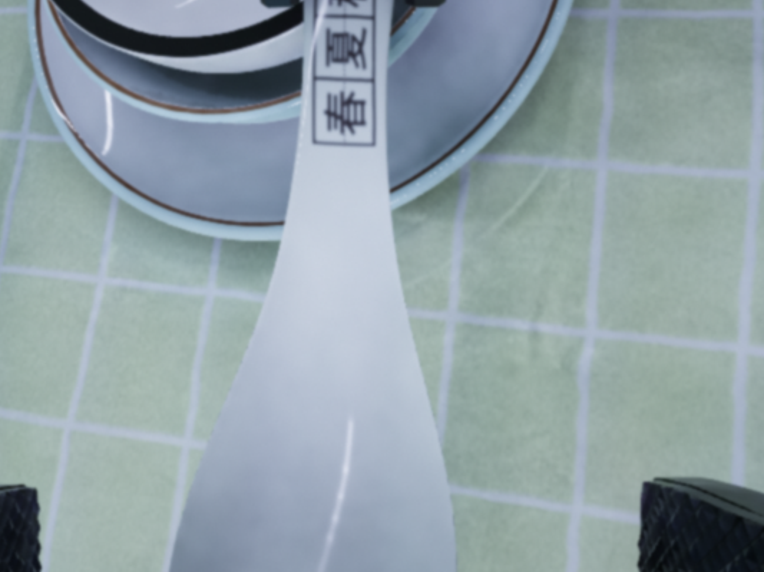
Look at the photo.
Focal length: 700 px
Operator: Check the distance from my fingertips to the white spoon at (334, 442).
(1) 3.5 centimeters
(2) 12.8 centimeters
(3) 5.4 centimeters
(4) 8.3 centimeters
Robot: (1) 3.5 centimeters
